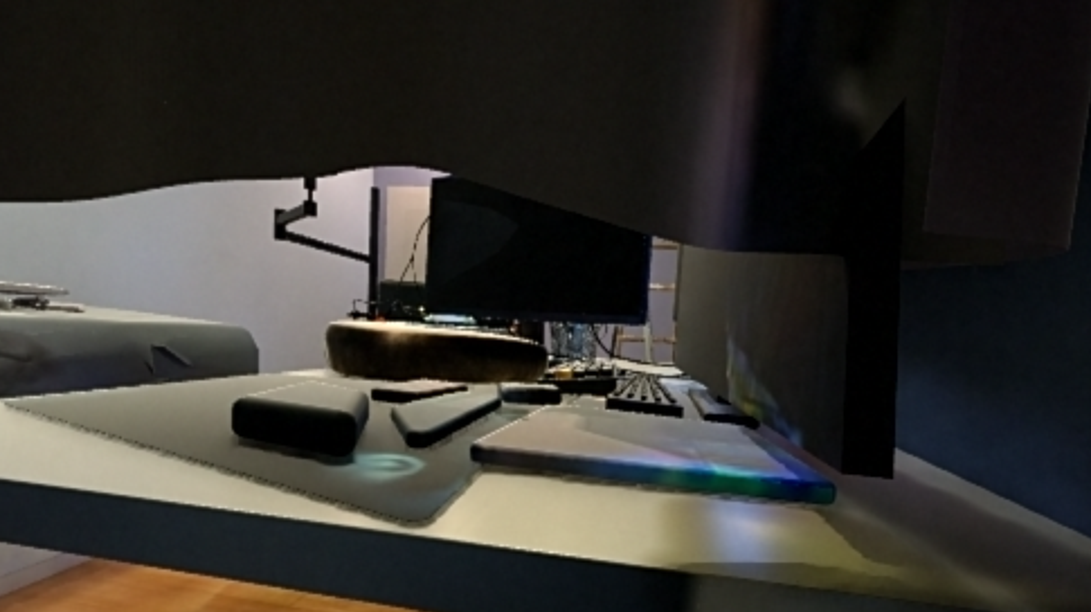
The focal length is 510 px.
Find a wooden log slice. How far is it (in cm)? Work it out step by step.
Location: (381, 349)
Opposite edges: (324, 346), (548, 363)
Apparent span = sqrt((548 - 324)**2 + (363 - 346)**2) = 225 px
True span ~ 33.8 cm
Distance from the camera = focal length * true span / apparent span = 510 * 33.8 / 225 = 76.6 cm
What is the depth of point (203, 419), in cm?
38.1
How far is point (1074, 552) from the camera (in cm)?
22.3
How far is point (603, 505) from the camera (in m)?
0.250
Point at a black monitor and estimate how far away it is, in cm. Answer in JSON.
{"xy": [799, 334], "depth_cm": 27.7}
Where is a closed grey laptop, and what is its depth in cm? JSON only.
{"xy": [648, 435], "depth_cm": 36.4}
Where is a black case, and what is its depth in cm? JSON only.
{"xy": [275, 412], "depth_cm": 30.8}
